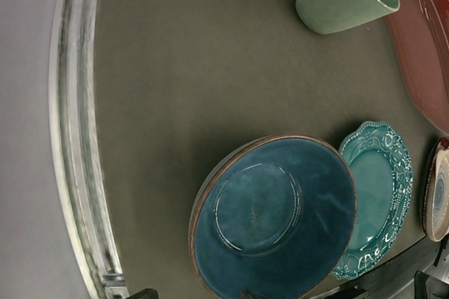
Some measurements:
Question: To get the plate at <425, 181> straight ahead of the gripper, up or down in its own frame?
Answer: down

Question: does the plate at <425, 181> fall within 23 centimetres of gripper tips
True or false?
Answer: false

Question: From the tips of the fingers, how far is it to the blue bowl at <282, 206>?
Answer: 14.3 centimetres

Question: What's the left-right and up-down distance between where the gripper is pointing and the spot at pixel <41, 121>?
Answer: left 17.4 centimetres; up 6.2 centimetres

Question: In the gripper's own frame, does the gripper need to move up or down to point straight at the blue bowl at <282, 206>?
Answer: down

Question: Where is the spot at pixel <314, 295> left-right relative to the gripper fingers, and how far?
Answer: right 16.6 centimetres

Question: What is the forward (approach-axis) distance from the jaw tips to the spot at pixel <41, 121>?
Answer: 13.9 centimetres

